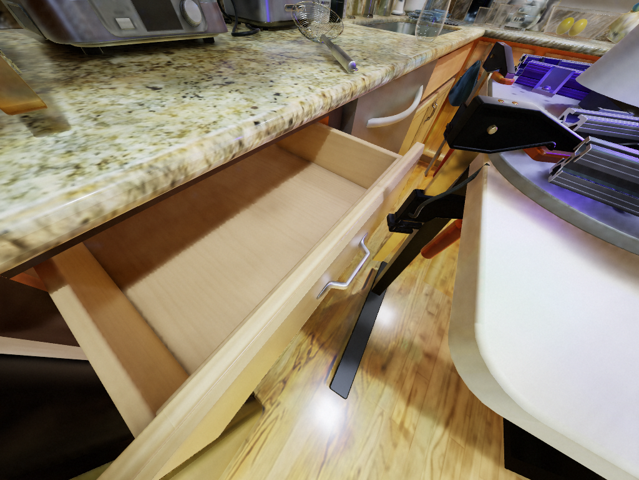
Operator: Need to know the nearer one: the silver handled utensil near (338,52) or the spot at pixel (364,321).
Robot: The silver handled utensil near (338,52)
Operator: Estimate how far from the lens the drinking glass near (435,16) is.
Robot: 584 mm
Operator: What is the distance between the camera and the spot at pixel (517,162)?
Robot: 145 mm
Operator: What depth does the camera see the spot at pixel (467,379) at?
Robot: 82 mm
